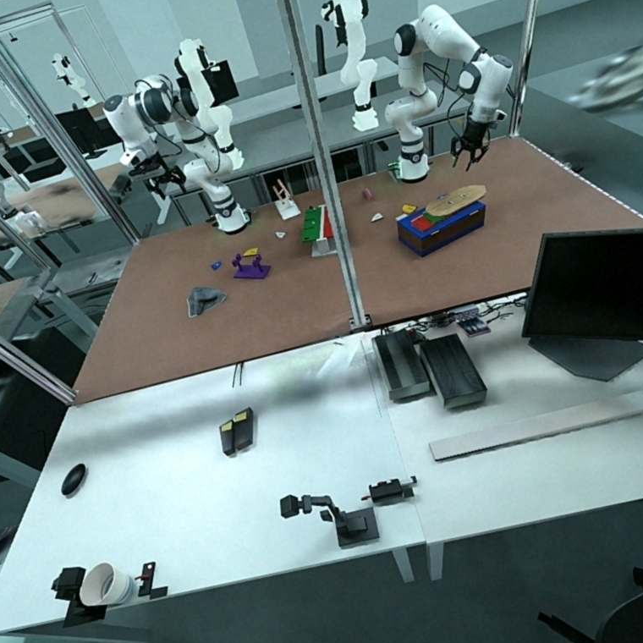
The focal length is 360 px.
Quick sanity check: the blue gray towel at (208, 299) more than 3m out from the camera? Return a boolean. False
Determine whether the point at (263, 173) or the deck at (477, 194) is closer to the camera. The deck at (477, 194)
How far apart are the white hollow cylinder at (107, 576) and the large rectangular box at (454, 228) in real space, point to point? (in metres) 1.66m
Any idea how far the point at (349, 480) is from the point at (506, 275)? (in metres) 0.96m
